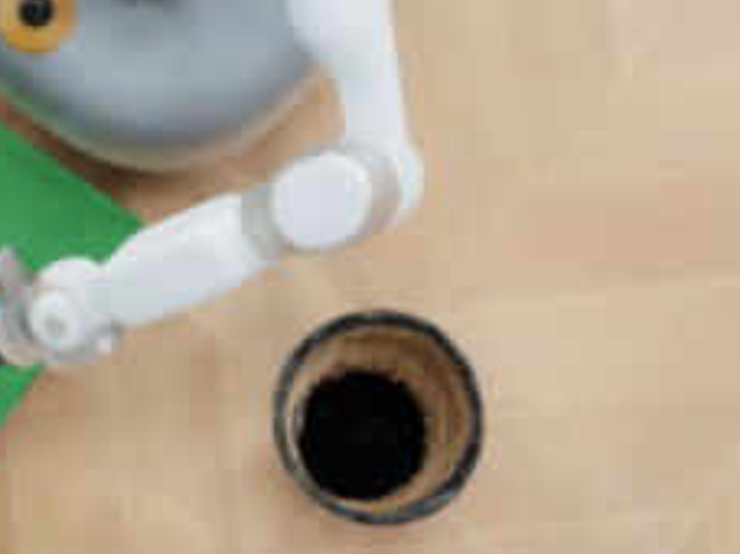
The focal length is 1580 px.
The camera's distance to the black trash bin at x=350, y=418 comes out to 2.0 metres.
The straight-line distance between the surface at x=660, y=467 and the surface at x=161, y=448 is 0.6 metres.
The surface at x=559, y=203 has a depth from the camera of 2.1 metres.
